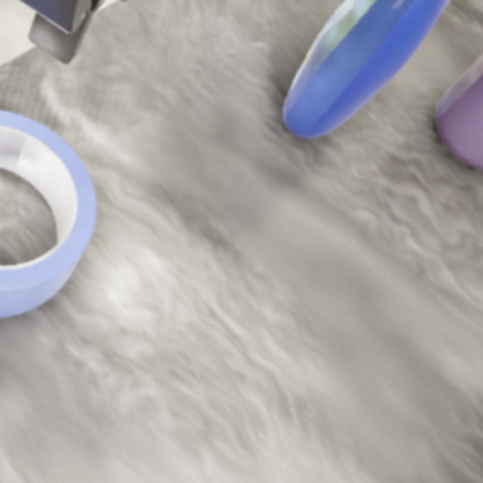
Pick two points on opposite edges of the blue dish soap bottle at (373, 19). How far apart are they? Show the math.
Real size ≈ 5.1 cm
Edge pixels: (347, 0), (415, 51)
Apparent size = √((415 − 347)² + (51 − 0)²) = 85 px
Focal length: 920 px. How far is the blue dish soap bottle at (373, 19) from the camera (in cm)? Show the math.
Depth = focal length × real size ÷ apparent size = 920 × 5.1 ÷ 85 = 55.2 cm
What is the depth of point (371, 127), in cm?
62.7
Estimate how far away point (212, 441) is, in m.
0.48
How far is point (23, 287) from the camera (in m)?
0.44
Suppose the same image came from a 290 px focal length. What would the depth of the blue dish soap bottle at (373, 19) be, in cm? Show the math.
Depth = focal length × real size ÷ apparent size = 290 × 5.1 ÷ 85 = 17.4 cm
